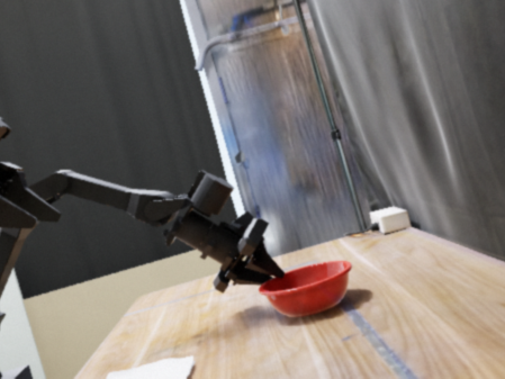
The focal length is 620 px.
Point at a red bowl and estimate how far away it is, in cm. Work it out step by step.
Position in the image: (303, 297)
Opposite edges: (268, 300), (348, 280)
Span in pixels = √((348 - 268)² + (300 - 280)²) = 82 px
Actual span ≈ 13.6 cm
Distance = focal length · actual span / span in pixels = 620 · 13.6 / 82 = 102.8 cm
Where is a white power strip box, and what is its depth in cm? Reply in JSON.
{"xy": [391, 217], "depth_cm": 153.1}
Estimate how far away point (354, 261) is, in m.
1.327
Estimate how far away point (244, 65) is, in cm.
285.2
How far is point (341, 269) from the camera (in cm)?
108.7
